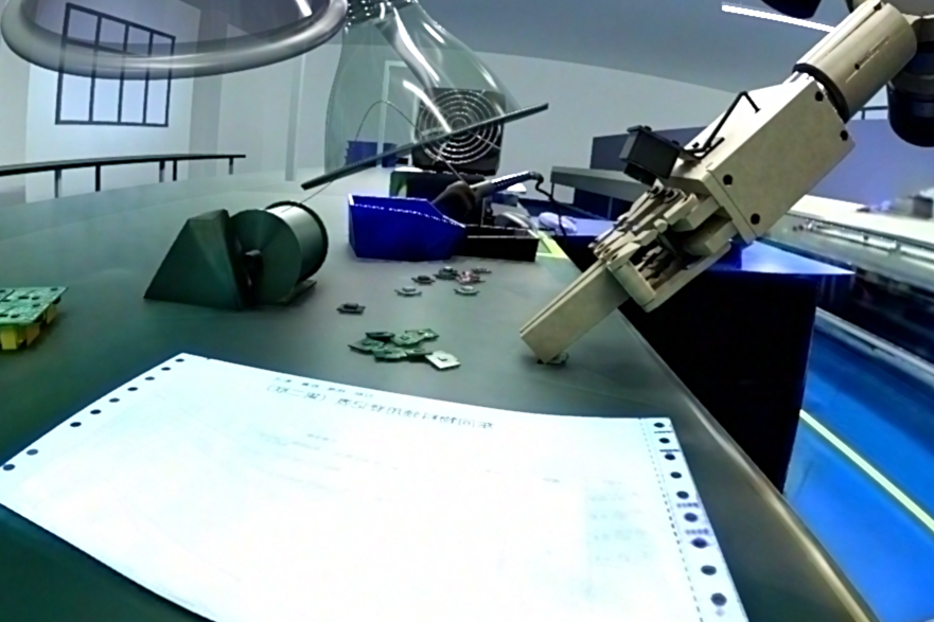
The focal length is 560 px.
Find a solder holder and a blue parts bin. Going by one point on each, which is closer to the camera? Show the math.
Solder holder: pixel (204, 264), depth: about 32.3 cm
Blue parts bin: pixel (401, 217), depth: about 52.1 cm
Comparison: 32.3 < 52.1
Closer: solder holder
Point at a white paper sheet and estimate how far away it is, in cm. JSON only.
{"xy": [473, 507], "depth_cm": 16.2}
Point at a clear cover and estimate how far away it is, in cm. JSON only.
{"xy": [380, 107], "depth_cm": 31.2}
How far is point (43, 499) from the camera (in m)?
0.130
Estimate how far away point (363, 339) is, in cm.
30.1
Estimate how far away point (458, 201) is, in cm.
66.0
